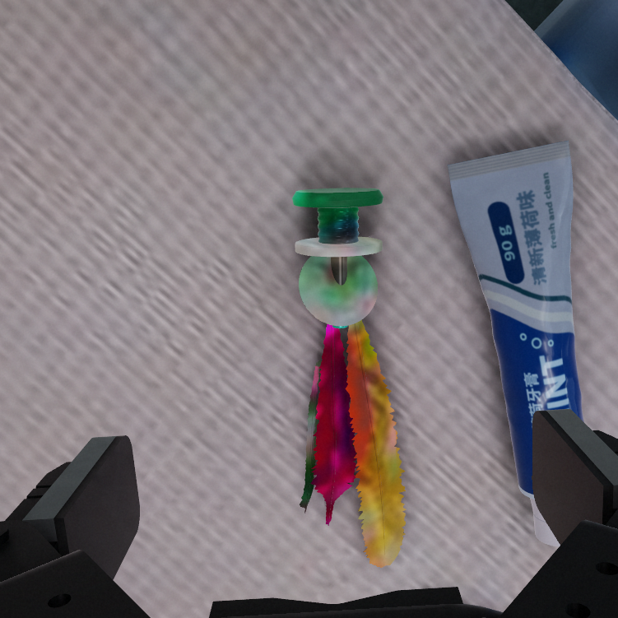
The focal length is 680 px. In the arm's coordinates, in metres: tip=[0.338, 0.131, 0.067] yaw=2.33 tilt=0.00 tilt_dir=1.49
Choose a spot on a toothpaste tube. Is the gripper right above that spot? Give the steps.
Toothpaste tube: pixel (518, 252)
Where the gripper would land: (328, 306)
Gap right in the image ≈ 0.087 m
Gap up in the image ≈ 0.019 m
Image right, in the arm's axes = (cos(yaw), sin(yaw)) = (cos(2.33), sin(2.33)) = (-0.688, 0.725)
Image up, in the arm's axes = (-sin(yaw), cos(yaw)) = (-0.725, -0.688)
Move = gap right * image right + gap up * image up = 0.087 * (-0.688, 0.725) + 0.019 * (-0.725, -0.688) = (-0.074, 0.050) m
Goal = tip + move = (0.338, 0.131) + (-0.074, 0.050) = (0.264, 0.181) m
Length of the move = sqrt((-0.074)^2 + 0.050^2) = 0.089 m
Lined up (within 0.02 m)? 0.089 >= 0.02, so no
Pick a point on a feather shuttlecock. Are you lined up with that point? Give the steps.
Feather shuttlecock: pixel (349, 293)
Where the gripper would land: (328, 306)
Gap right in the image ≈ 0.010 m
Gap up in the image ≈ 0.005 m
Image right, in the arm's axes = (cos(yaw), sin(yaw)) = (cos(2.33), sin(2.33)) = (-0.688, 0.725)
Image up, in the arm's axes = (-sin(yaw), cos(yaw)) = (-0.725, -0.688)
Move = gap right * image right + gap up * image up = 0.010 * (-0.688, 0.725) + 0.005 * (-0.725, -0.688) = (-0.011, 0.004) m
Goal = tip + move = (0.338, 0.131) + (-0.011, 0.004) = (0.327, 0.135) m
Length of the move = sqrt((-0.011)^2 + 0.004^2) = 0.012 m
Lined up (within 0.02 m)? 0.012 < 0.02, so yes
